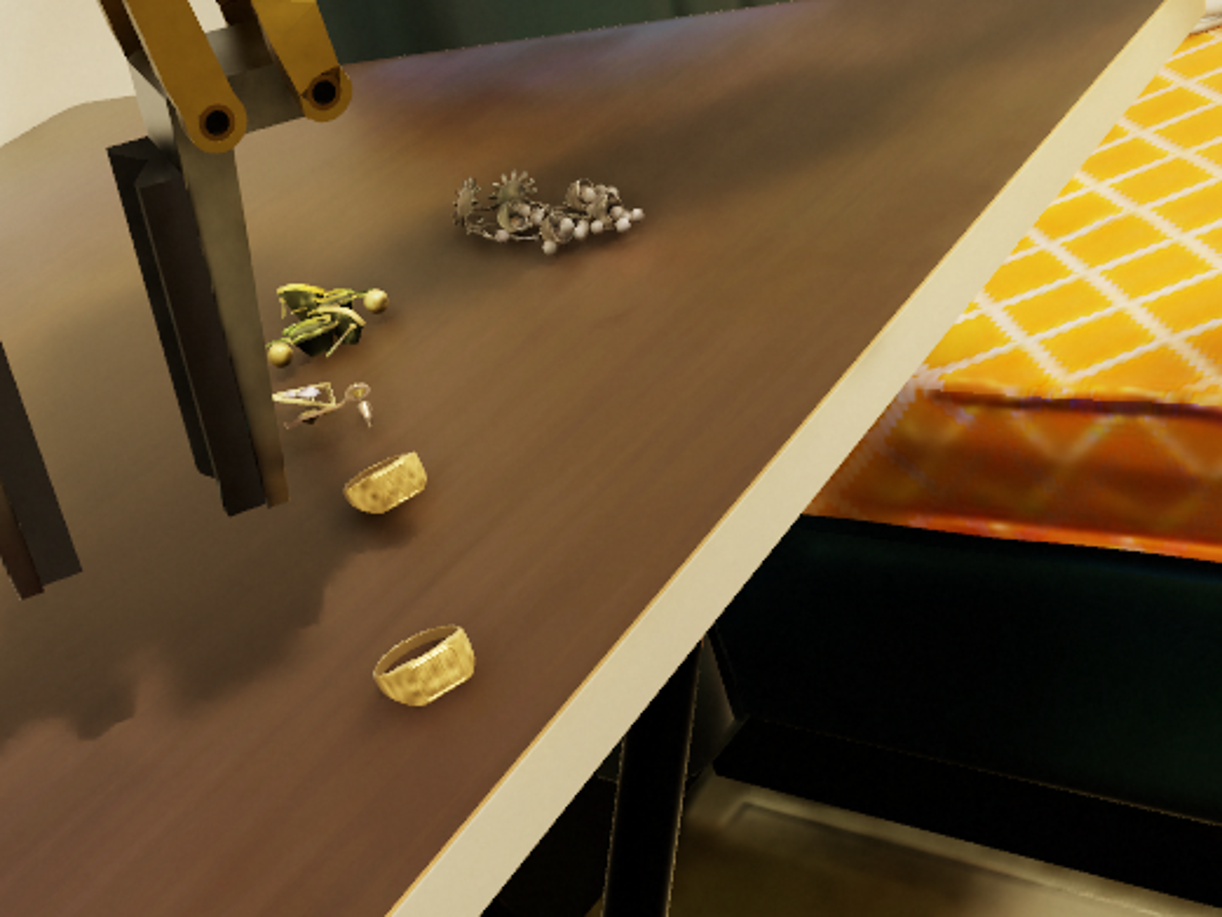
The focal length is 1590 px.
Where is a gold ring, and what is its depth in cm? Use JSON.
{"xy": [437, 669], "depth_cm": 29.5}
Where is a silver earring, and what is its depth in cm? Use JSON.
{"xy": [559, 228], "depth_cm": 46.0}
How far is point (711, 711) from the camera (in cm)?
117.1
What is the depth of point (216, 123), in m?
0.255
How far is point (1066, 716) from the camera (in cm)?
99.7
